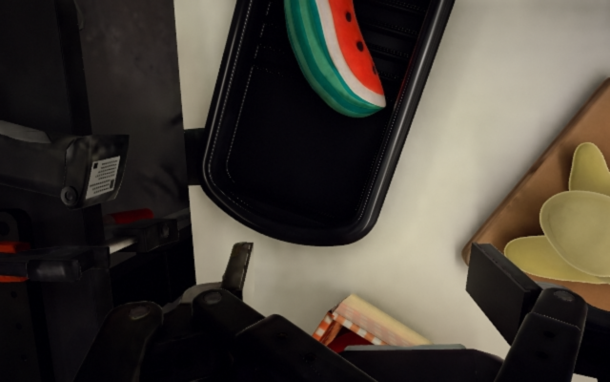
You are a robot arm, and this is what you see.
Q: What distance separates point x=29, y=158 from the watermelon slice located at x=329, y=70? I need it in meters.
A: Estimated: 0.209 meters.
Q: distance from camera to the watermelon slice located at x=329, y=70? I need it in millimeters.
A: Roughly 284 millimeters.
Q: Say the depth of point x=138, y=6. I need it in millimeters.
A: About 1146 millimeters from the camera.
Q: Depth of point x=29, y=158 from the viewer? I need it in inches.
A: Roughly 10.4 inches from the viewpoint.
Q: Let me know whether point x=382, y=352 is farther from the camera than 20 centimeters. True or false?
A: False
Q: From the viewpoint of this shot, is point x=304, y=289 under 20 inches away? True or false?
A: True
